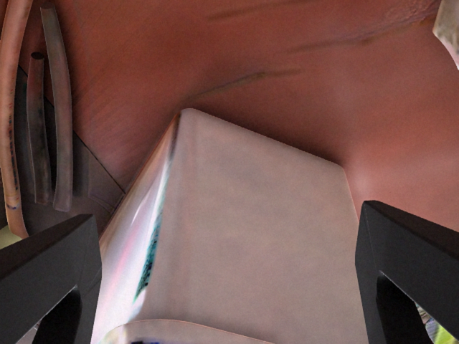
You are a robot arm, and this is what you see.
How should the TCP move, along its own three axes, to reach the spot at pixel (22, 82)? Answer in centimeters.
left by 10.8, then down by 3.2, then forward by 18.4
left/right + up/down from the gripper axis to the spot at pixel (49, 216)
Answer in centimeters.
left by 12.3, then down by 14.0
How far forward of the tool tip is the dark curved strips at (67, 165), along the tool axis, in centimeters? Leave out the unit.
19.2
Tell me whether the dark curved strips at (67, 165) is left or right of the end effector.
left
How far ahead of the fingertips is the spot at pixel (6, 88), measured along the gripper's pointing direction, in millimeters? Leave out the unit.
175
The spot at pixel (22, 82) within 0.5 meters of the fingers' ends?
yep
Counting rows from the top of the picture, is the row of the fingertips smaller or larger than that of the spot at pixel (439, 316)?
smaller
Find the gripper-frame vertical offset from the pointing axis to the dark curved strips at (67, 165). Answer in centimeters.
down by 8.5
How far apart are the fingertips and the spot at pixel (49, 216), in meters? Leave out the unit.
0.291
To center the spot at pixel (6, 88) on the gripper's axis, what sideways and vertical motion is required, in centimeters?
left by 11.3, then down by 3.1
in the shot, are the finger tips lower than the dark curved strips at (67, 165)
yep
